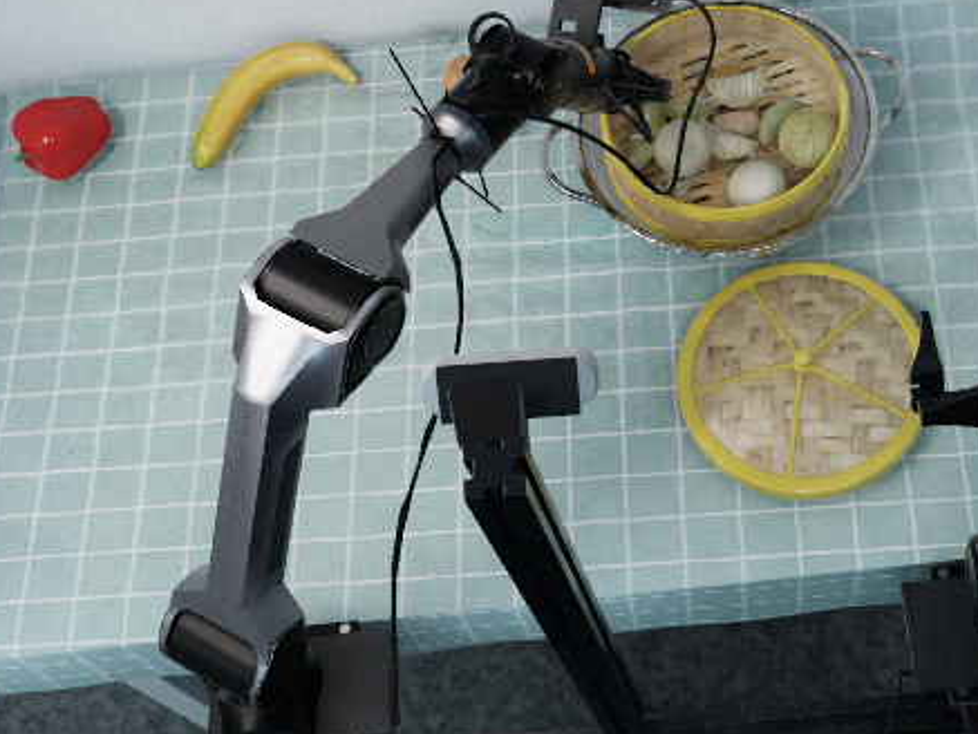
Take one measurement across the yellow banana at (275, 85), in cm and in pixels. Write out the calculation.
True size ≈ 15.5 cm
Endpoints: (195, 132), (333, 53)
Apparent size = √((333 − 195)² + (132 − 53)²) = 159 px
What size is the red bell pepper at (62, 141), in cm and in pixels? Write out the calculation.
True size ≈ 8.2 cm
Endpoints: (62, 96), (62, 180)
Apparent size = 180 − 96 = 84 px
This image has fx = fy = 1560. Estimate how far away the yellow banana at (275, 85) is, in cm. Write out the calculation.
Distance = focal length × true size / apparent size = 1560 × 15.5 / 159 = 152.1 cm
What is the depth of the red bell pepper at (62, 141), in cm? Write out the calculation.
Distance = focal length × true size / apparent size = 1560 × 8.2 / 84 = 152.3 cm
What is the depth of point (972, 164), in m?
1.45
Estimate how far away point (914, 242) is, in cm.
142.3
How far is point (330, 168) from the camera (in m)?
1.52
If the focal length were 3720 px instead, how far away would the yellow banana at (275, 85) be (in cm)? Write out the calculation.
Distance = focal length × true size / apparent size = 3720 × 15.5 / 159 = 362.6 cm
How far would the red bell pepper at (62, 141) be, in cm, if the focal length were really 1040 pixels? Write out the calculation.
Distance = focal length × true size / apparent size = 1040 × 8.2 / 84 = 101.5 cm
